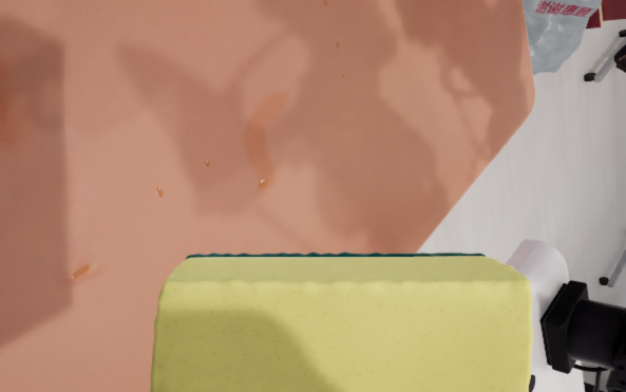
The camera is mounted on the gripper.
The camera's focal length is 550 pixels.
What's the range from the camera to point x=420, y=15? No need to be exact. Reply in plain English.
I'd estimate 16 inches.
From the camera's viewpoint, is point x=516, y=37 closer in than point x=280, y=323? Answer yes or no.
no
I need to know which of point x=65, y=73 and point x=392, y=194 is farther from the camera. Reply in plain English.
Point x=392, y=194 is further.
what is distance of point x=382, y=174 to the camera
No need to be exact. Reply in plain English.
Point x=382, y=174 sits about 16 inches away.
Tell me the distance between point x=280, y=323 and point x=420, y=15. No need to be exact. Reply in plain English.
Estimated: 14 inches.
Compute the depth of point x=506, y=323 in camera coordinates. No need to be exact. Reply in plain English.
I'd estimate 4 inches.
